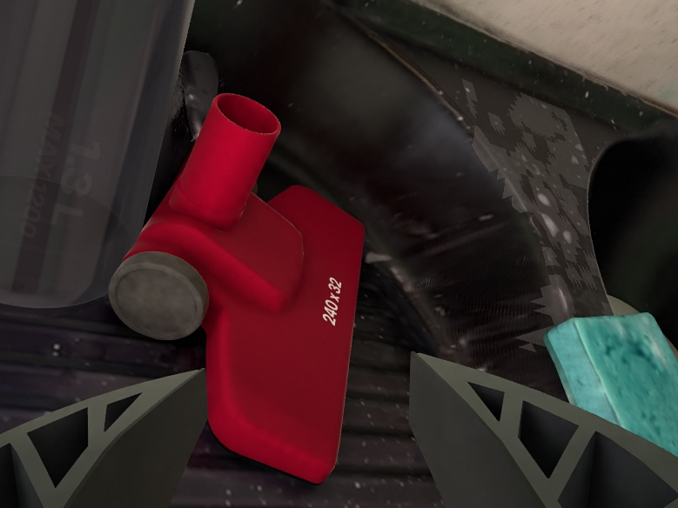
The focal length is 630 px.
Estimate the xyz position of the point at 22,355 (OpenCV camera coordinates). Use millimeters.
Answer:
(-154, 49, 299)

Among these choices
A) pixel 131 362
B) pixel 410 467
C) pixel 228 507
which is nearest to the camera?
pixel 228 507

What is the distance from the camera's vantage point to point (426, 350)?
1.517 feet

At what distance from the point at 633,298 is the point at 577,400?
448mm

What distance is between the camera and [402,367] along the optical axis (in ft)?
1.43

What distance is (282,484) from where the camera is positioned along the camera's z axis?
0.32m

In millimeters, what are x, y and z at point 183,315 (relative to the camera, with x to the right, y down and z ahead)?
(-84, 33, 334)

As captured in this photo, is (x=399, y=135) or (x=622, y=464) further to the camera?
(x=399, y=135)

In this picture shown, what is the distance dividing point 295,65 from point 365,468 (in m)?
0.31

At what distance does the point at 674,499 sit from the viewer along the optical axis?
0.07m

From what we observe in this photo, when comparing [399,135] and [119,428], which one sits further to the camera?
[399,135]

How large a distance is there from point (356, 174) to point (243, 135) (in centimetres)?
21.7

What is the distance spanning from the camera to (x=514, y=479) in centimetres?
7.7

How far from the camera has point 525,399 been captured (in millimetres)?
97

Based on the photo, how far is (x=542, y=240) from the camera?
1.529 feet

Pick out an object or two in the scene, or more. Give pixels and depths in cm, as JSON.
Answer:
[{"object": "red vacuum floor nozzle", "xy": [222, 237], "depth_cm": 35.5}, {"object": "translucent canister", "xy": [53, 227], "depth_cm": 28.9}]

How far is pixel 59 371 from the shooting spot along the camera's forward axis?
11.85 inches

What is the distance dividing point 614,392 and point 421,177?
0.22m
